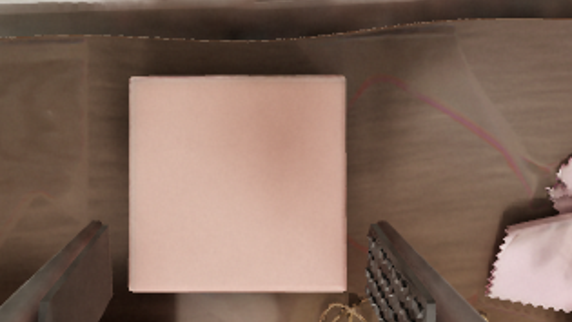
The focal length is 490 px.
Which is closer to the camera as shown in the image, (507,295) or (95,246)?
(95,246)

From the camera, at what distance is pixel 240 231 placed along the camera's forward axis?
0.540 ft

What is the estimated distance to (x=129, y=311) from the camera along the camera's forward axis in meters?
0.193

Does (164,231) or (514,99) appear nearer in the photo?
(164,231)

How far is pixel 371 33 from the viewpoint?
19.7 centimetres

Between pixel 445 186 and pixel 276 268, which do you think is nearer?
pixel 276 268

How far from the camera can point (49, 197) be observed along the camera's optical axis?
0.617 ft

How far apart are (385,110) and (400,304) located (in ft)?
0.305

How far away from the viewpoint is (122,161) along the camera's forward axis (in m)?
0.190

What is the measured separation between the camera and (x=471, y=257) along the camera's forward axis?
20.4 cm

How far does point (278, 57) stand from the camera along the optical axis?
7.63 inches

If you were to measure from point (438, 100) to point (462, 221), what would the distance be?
4.9 centimetres

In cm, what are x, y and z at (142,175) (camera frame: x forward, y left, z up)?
(16.1, 4.9, -0.5)

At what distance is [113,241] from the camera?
0.627ft

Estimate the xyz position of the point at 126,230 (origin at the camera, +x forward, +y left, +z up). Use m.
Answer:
(0.191, 0.064, -0.028)

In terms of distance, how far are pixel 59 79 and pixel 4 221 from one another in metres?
0.061

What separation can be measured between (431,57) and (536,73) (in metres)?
0.043

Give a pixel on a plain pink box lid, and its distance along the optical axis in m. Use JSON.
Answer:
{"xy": [231, 161], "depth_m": 0.163}
